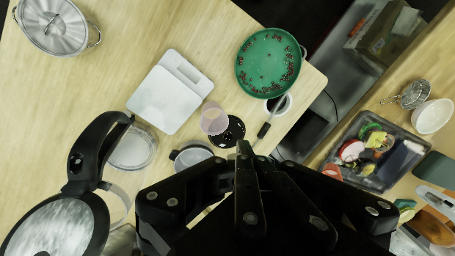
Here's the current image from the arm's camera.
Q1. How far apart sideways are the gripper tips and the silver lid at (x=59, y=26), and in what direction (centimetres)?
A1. left: 33 centimetres

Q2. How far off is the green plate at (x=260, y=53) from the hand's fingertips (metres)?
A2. 0.36 metres

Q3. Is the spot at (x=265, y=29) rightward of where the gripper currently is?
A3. yep

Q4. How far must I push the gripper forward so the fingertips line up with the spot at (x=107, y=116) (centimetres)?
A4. 17 centimetres

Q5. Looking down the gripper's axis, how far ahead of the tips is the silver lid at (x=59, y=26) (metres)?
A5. 0.21 metres

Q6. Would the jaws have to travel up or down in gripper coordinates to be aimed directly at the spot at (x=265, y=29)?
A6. up

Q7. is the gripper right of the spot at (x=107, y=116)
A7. yep

